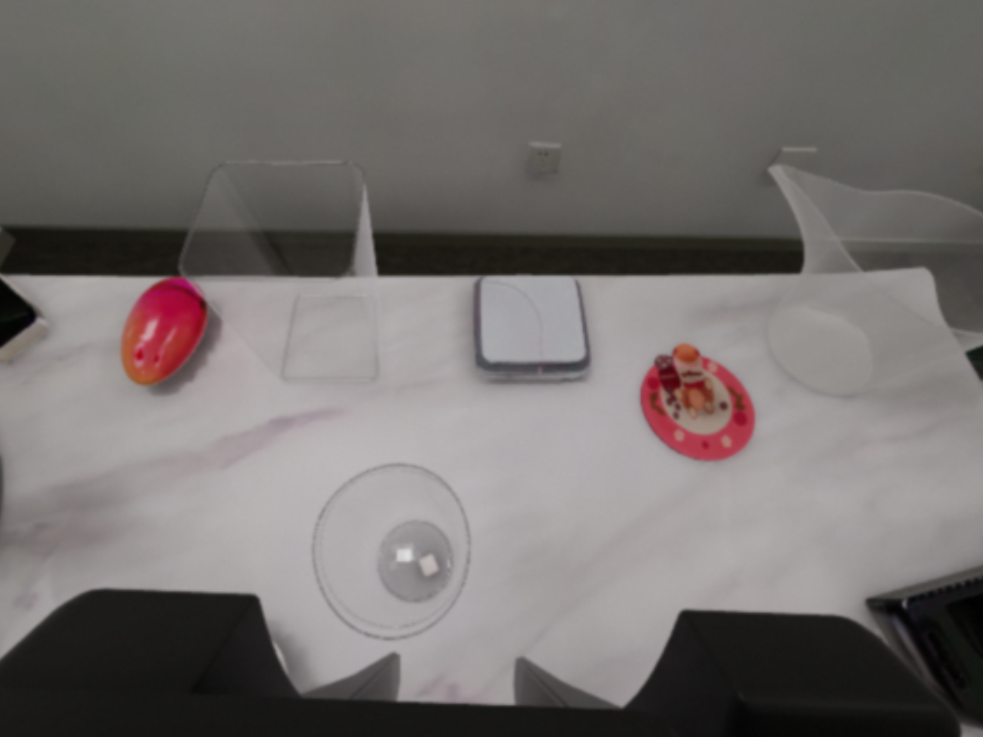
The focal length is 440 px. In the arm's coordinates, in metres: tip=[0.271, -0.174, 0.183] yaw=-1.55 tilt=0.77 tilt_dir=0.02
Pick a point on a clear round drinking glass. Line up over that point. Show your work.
Clear round drinking glass: at (381, 548)
Spot straight below the gripper: (456, 623)
Error right in the picture ≈ -0.066 m
Error up in the picture ≈ 0.053 m
Picture right, in the arm's axes = (cos(yaw), sin(yaw)) = (cos(-1.55), sin(-1.55)) = (0.021, -1.000)
Picture up, in the arm's axes = (-sin(yaw), cos(yaw)) = (1.000, 0.021)
Move = error right * picture right + error up * picture up = -0.066 * (0.021, -1.000) + 0.053 * (1.000, 0.021) = (0.052, 0.067) m
New position = tip + move = (0.271, -0.174) + (0.052, 0.067) = (0.323, -0.107) m
Length of the move = sqrt(0.052^2 + 0.067^2) = 0.085 m
Already lined up (within 0.02 m)? 0.085 >= 0.02, so no
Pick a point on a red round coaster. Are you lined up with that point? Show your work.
Red round coaster: at (683, 395)
Spot straight below the gripper: (456, 623)
Error right in the picture ≈ 0.219 m
Error up in the picture ≈ 0.206 m
Picture right, in the arm's axes = (cos(yaw), sin(yaw)) = (cos(-1.55), sin(-1.55)) = (0.021, -1.000)
Picture up, in the arm's axes = (-sin(yaw), cos(yaw)) = (1.000, 0.021)
Move = error right * picture right + error up * picture up = 0.219 * (0.021, -1.000) + 0.206 * (1.000, 0.021) = (0.211, -0.215) m
New position = tip + move = (0.271, -0.174) + (0.211, -0.215) = (0.482, -0.389) m
Length of the move = sqrt(0.211^2 + (-0.215)^2) = 0.301 m
Lined up (within 0.02 m)? 0.301 >= 0.02, so no
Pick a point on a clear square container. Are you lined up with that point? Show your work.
Clear square container: at (264, 223)
Spot straight below the gripper: (456, 623)
Error right in the picture ≈ -0.187 m
Error up in the picture ≈ 0.315 m
Picture right, in the arm's axes = (cos(yaw), sin(yaw)) = (cos(-1.55), sin(-1.55)) = (0.021, -1.000)
Picture up, in the arm's axes = (-sin(yaw), cos(yaw)) = (1.000, 0.021)
Move = error right * picture right + error up * picture up = -0.187 * (0.021, -1.000) + 0.315 * (1.000, 0.021) = (0.311, 0.194) m
New position = tip + move = (0.271, -0.174) + (0.311, 0.194) = (0.582, 0.020) m
Length of the move = sqrt(0.311^2 + 0.194^2) = 0.367 m
Lined up (within 0.02 m)? 0.367 >= 0.02, so no
